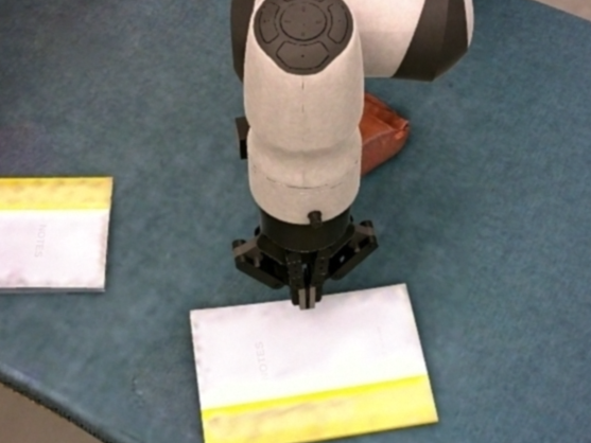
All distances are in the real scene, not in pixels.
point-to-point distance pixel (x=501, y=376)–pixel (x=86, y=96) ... 54.2 centimeters
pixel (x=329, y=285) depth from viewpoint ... 118.6 centimeters
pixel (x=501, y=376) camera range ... 112.4 centimeters
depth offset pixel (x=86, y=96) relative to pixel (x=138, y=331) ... 18.1 centimeters
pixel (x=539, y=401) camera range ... 110.8 centimeters
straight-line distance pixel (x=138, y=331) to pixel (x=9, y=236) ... 16.9 centimeters
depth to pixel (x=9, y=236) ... 121.1 centimeters
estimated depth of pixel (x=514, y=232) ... 122.3 centimeters
